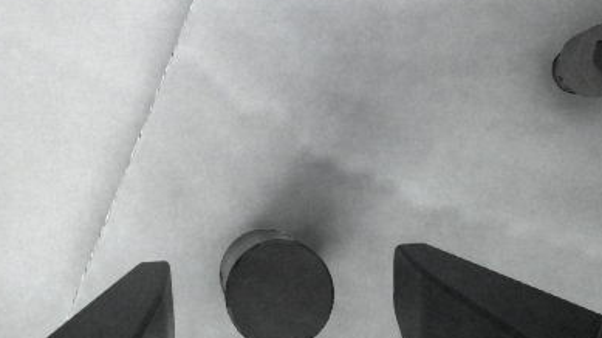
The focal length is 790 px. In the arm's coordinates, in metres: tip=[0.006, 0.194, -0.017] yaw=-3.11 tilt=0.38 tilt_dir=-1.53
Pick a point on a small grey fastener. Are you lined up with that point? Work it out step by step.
Small grey fastener: at (598, 50)
Going straight down, the gripper lands at: (281, 286)
Error right in the picture ~ 0.063 m
Error up in the picture ~ 0.036 m
Picture right, in the arm's axes = (cos(yaw), sin(yaw)) = (cos(-3.11), sin(-3.11)) = (-1.000, -0.032)
Picture up, in the arm's axes = (-sin(yaw), cos(yaw)) = (0.032, -1.000)
Move = error right * picture right + error up * picture up = 0.063 * (-1.000, -0.032) + 0.036 * (0.032, -1.000) = (-0.062, -0.038) m
Target = tip + move = (0.006, 0.194) + (-0.062, -0.038) = (-0.056, 0.156) m
Distance to move = sqrt((-0.062)**2 + (-0.038)**2) = 0.073 m
Lined up (within 0.02 m)? 0.073 >= 0.02, so no
